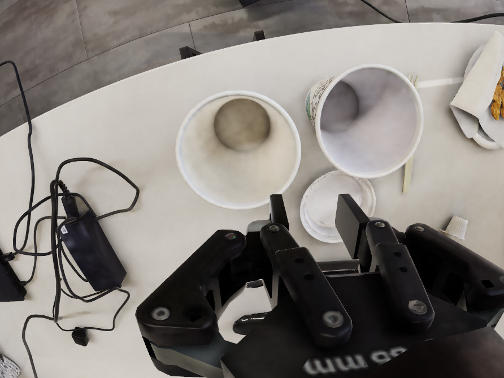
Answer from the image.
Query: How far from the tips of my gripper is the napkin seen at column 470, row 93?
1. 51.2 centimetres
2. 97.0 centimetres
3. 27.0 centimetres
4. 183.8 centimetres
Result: 3. 27.0 centimetres
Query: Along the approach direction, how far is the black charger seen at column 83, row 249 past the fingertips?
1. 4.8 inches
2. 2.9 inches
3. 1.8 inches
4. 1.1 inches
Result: 1. 4.8 inches
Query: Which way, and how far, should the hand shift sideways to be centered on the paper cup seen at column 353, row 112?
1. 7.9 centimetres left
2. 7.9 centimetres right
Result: 2. 7.9 centimetres right
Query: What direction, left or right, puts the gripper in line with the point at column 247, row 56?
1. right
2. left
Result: 2. left
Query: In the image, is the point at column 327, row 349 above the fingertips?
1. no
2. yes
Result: 1. no
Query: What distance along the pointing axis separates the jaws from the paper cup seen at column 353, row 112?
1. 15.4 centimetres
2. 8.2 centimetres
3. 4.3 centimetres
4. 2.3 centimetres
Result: 1. 15.4 centimetres
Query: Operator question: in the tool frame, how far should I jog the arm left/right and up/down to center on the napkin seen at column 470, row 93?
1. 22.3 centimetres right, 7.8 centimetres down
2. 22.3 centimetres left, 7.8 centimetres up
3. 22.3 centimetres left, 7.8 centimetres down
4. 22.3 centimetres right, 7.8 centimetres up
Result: 4. 22.3 centimetres right, 7.8 centimetres up
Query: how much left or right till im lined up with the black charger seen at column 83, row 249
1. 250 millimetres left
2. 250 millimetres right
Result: 1. 250 millimetres left
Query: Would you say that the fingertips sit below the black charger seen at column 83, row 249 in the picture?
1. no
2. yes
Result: 1. no
